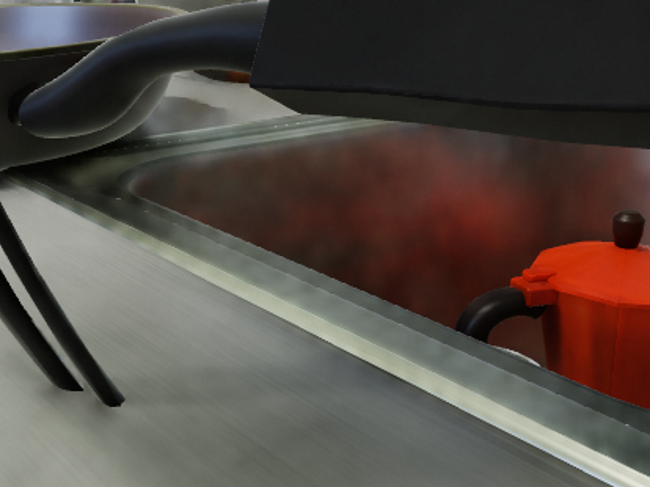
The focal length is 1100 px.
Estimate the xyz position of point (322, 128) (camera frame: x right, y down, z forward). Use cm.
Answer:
(-0.1, -6.2, 59.5)

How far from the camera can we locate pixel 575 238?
2.323 ft

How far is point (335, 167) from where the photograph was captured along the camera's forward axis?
58.6 cm

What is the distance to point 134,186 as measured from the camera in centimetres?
49.7

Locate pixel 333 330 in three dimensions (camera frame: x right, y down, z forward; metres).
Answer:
(0.002, 0.024, 0.298)

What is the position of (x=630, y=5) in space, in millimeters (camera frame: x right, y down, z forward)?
(51, -40, 186)

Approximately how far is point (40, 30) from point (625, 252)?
39.1cm

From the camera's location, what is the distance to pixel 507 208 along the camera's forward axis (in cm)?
67.1

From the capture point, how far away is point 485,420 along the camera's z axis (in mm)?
250

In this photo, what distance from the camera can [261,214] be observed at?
0.565 m

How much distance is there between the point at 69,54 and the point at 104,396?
254mm

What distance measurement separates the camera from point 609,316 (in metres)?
0.587

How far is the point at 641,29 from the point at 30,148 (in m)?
0.358

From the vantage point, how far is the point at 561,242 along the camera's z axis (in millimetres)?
705

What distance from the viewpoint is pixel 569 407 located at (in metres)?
0.249
